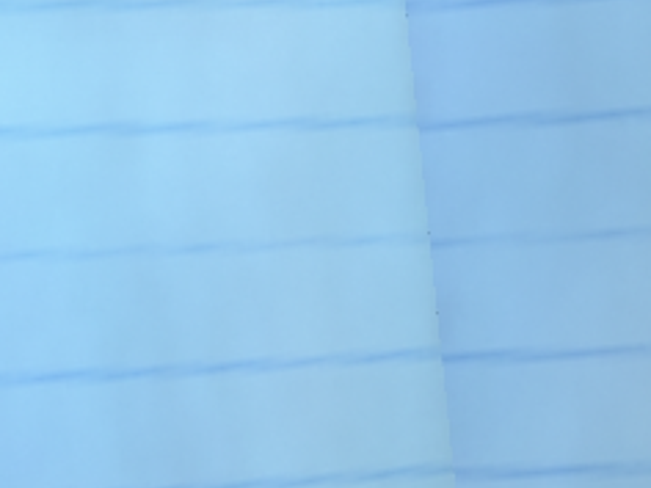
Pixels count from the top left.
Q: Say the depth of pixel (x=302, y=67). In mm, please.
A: Approx. 80mm
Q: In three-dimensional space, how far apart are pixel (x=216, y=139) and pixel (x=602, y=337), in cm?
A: Approx. 2.7cm
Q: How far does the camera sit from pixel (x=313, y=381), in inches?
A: Approx. 3.2in
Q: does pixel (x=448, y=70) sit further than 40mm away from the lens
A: Yep
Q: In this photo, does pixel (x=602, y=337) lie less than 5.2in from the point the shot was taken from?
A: Yep
